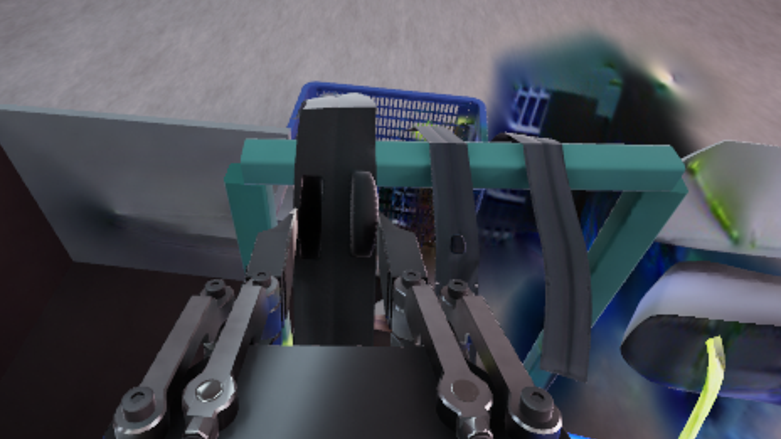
the long black strip at x=564, y=256 offset from gripper (L/R): right by 164 millimetres
the long black strip at x=564, y=256 along-axis offset from the jaw tips: 118 millimetres
